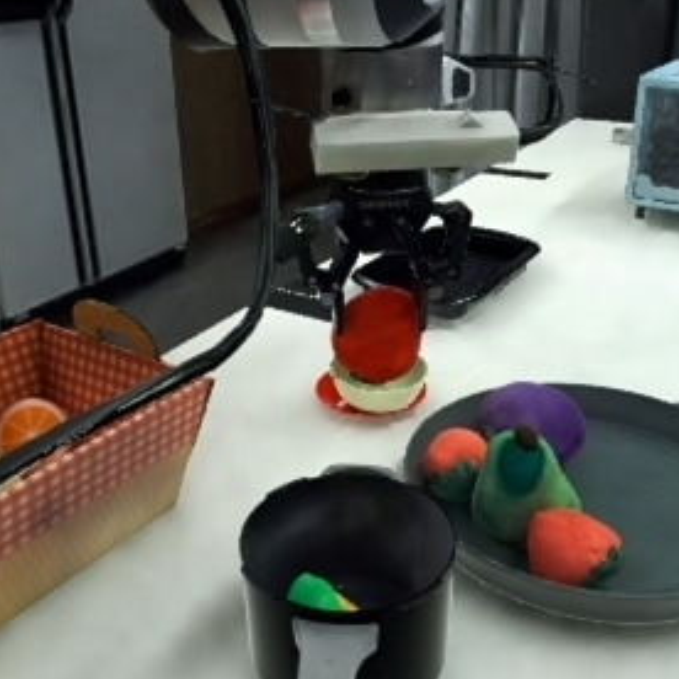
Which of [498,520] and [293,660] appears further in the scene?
[498,520]

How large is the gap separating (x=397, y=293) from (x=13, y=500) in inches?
13.20

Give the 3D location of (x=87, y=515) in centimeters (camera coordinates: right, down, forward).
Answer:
(-15.3, 10.6, 53.3)

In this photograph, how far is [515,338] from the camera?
0.863 metres

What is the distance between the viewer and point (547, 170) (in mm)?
1478

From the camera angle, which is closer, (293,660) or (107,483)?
(293,660)

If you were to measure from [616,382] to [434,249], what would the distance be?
37.5cm

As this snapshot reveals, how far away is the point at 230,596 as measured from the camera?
1.749 ft

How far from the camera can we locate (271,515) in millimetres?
492

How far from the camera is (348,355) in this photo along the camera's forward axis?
68.4cm

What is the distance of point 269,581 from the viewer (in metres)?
0.504

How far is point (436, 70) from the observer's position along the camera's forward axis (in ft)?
1.957

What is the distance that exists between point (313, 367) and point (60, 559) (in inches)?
13.10

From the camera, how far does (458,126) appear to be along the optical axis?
0.552 metres

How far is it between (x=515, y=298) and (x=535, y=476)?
46.0cm

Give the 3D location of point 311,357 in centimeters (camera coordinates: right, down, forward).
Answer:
(-2.6, 1.7, 82.9)
